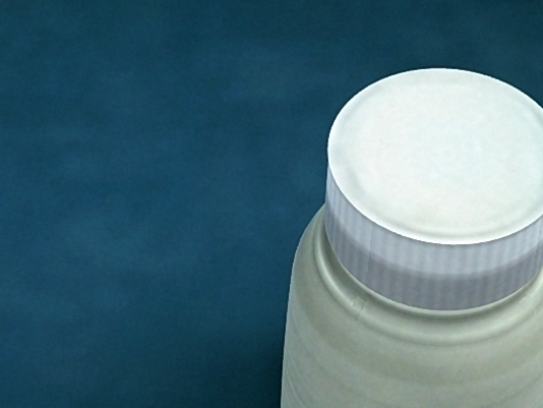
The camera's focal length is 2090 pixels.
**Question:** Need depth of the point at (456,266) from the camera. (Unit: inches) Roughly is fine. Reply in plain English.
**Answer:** The depth is 17 inches.

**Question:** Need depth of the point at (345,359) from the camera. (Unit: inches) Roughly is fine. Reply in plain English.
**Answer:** The depth is 18 inches.

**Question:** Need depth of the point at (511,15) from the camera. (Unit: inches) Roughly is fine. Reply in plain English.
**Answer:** The depth is 25 inches.

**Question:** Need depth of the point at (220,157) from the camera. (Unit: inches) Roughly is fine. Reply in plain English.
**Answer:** The depth is 23 inches.

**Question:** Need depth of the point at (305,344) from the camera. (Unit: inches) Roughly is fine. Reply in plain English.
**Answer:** The depth is 19 inches.

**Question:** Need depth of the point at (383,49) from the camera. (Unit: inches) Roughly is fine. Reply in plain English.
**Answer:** The depth is 24 inches.

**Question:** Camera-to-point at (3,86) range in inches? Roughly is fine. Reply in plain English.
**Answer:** About 24 inches from the camera.

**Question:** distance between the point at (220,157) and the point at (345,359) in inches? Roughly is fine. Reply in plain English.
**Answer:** Looks like 5 inches.

